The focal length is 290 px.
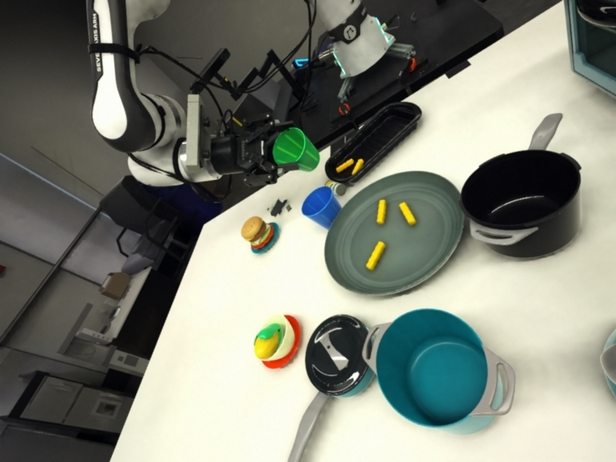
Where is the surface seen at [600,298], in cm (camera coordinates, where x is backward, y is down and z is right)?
(-29.9, 7.0, 30.5)

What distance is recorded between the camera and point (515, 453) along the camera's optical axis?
27.4 cm

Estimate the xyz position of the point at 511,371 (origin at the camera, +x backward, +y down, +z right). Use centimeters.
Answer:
(-24.4, 12.0, 17.3)

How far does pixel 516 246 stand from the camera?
33.8 cm

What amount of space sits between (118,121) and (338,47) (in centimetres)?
66.6

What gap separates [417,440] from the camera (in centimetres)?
32.6

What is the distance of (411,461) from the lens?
319 mm

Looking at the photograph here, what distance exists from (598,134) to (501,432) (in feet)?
1.340

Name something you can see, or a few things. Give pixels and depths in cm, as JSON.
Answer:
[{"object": "blue cup", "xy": [328, 205], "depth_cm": 56.4}, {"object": "teal pot", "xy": [419, 363], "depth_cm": 36.8}, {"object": "cookware", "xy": [344, 332], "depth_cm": 42.7}, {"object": "black baking tray", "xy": [390, 126], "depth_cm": 71.5}, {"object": "black pot", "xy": [512, 202], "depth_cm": 41.0}, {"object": "teal frying pan", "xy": [296, 453], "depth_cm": 37.1}]

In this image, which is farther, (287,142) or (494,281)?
(287,142)

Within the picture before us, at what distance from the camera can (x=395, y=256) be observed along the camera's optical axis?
48.1cm

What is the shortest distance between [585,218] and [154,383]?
909 millimetres

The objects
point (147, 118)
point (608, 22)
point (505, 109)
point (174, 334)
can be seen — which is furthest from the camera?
point (174, 334)

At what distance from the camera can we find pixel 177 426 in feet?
1.911

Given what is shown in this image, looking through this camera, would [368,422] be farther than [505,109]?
No

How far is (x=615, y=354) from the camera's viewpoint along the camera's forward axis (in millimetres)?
195

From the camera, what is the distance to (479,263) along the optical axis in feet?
1.298

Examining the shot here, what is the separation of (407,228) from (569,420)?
30.2cm
